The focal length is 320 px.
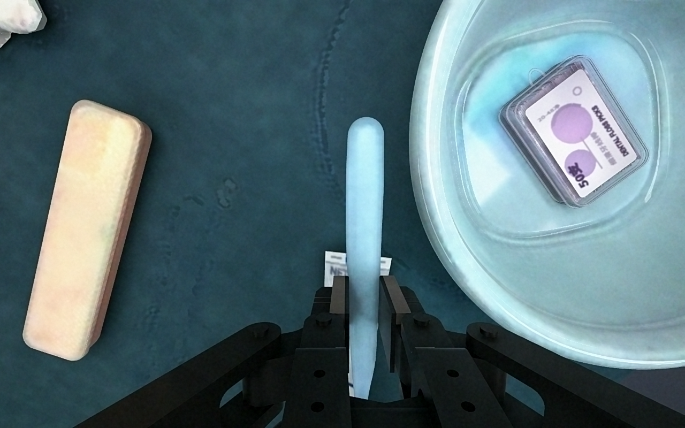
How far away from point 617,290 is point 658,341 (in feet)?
0.148

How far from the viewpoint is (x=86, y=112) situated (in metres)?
0.226

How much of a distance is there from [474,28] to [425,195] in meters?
0.127

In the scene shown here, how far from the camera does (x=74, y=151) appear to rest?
23.0 cm

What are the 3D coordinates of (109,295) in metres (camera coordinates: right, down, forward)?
(-0.198, 0.070, 0.270)

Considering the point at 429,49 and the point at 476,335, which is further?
the point at 429,49

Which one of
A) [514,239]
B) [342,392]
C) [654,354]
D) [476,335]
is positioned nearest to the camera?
[342,392]

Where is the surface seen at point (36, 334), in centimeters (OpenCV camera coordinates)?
(-24.7, 9.7, 25.6)

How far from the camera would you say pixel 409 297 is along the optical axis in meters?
0.126

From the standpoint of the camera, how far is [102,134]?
0.228 meters

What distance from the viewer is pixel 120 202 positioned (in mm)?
237

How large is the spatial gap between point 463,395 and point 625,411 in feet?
0.110

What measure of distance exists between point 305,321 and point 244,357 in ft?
0.072

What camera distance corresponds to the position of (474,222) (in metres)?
0.260

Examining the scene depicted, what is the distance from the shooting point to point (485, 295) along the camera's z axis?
0.168 m

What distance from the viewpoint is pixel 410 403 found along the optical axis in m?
0.068

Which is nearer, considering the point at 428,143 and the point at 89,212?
the point at 428,143
